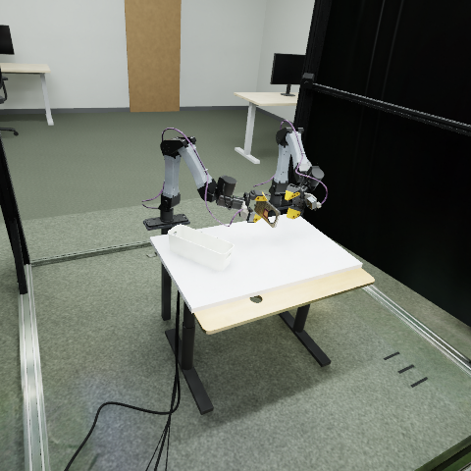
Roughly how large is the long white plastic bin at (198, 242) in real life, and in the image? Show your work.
Actual size ~ 27.3 cm
Opposite edges: (168, 234), (230, 259)
Apparent size = sqrt((230 - 168)**2 + (259 - 234)**2) = 67 px
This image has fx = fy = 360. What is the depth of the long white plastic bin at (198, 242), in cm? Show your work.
Depth = focal length * actual size / apparent size = 360 * 27.3 / 67 = 146.7 cm
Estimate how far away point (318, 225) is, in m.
3.043
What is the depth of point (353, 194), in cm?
261.2
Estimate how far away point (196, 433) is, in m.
1.515
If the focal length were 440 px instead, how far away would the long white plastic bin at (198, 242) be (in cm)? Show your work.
Depth = focal length * actual size / apparent size = 440 * 27.3 / 67 = 179.3 cm
